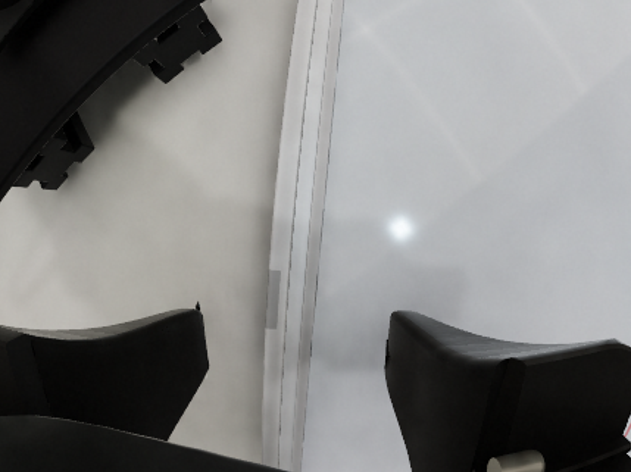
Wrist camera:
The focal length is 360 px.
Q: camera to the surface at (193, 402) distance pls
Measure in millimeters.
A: about 148 millimeters
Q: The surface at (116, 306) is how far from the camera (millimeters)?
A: about 144 millimeters
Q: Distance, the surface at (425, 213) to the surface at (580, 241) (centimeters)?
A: about 7.3 centimeters
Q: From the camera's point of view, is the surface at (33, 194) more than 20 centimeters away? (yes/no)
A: no
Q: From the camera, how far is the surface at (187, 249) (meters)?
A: about 0.139 meters
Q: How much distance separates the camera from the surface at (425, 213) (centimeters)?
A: about 12.4 centimeters
